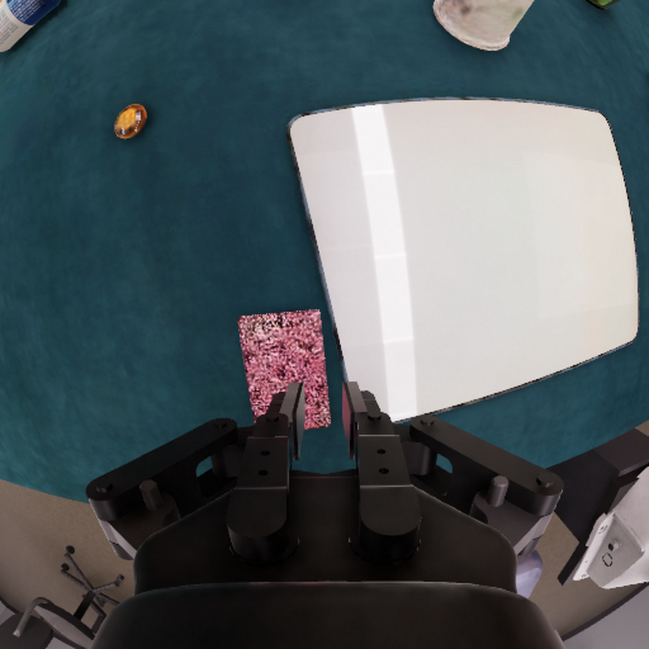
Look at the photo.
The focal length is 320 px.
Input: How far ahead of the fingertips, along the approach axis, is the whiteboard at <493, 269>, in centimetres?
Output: About 6.7 centimetres along the axis.
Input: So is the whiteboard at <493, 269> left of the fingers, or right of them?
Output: Going by the photo, right.
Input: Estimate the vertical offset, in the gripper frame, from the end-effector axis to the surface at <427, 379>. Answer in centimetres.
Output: The up/down offset of the surface at <427, 379> from the tool axis, in the gripper frame, is 1.3 centimetres down.
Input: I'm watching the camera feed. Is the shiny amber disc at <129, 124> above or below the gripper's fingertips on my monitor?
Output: In the shot, the shiny amber disc at <129, 124> is above the gripper's fingertips.
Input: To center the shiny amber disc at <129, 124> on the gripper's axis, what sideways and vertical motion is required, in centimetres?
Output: You'd move 14.7 centimetres to the left and 18.2 centimetres up.
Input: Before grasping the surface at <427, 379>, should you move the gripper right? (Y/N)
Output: Y
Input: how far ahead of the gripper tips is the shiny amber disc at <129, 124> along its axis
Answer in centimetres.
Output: It's 6.4 centimetres.
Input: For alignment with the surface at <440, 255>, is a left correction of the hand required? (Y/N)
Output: N
